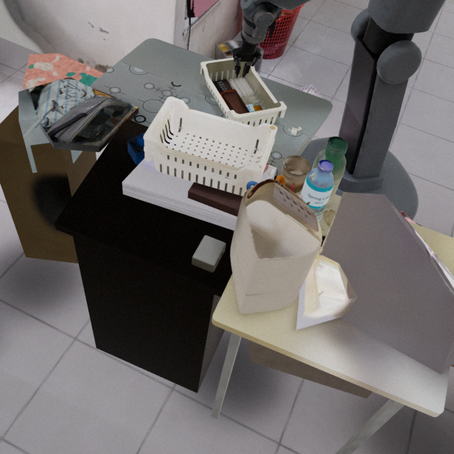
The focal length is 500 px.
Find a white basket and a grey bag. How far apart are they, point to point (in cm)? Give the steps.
White basket: pixel (205, 133), depth ≈ 135.7 cm
Grey bag: pixel (84, 119), depth ≈ 152.8 cm
Gap in the image plane ≈ 38.3 cm
Depth gap = 152.8 - 135.7 = 17.1 cm
Total distance = √(gap in the image plane² + depth gap²) = √(38.3² + 17.1²) = 41.9 cm
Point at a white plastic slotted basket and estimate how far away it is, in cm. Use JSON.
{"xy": [263, 91], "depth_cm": 168.4}
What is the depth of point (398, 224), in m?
1.130
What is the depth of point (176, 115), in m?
1.343
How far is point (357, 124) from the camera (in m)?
1.920
